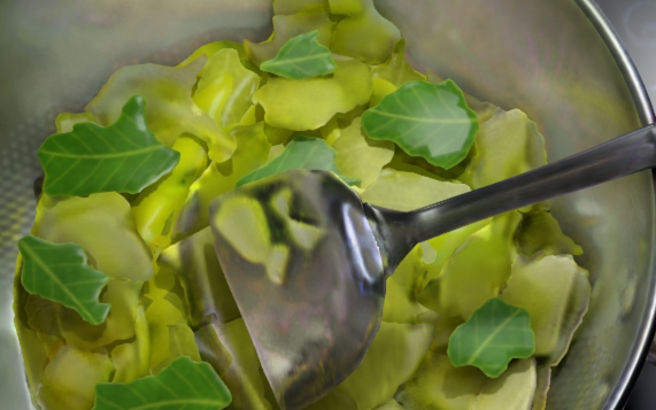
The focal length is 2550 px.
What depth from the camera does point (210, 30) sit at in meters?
1.052

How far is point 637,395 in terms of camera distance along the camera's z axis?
3.248 feet

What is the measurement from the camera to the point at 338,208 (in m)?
0.938

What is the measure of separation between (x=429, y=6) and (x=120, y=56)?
0.129 meters

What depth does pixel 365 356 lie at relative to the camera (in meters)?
0.976

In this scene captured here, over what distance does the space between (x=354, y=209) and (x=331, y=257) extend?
0.067ft

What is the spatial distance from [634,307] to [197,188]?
0.589ft

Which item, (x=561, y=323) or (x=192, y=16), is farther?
(x=192, y=16)

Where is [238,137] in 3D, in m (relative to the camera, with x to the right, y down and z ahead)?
(-0.036, -0.027, 1.010)

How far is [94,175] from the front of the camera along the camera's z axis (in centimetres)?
101.3

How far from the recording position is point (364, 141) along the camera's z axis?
3.316 ft

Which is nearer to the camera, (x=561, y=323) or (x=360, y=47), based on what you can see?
(x=561, y=323)

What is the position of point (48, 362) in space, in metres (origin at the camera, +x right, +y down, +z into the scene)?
(-0.110, 0.062, 1.008)

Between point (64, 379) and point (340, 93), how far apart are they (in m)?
0.157

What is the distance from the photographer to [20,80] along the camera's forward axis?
3.383 ft

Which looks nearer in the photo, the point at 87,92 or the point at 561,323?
the point at 561,323

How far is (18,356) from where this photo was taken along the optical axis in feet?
3.321

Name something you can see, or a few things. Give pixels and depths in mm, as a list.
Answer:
- metal spatula (306, 322): 951 mm
- chopped cabbage (456, 284): 977 mm
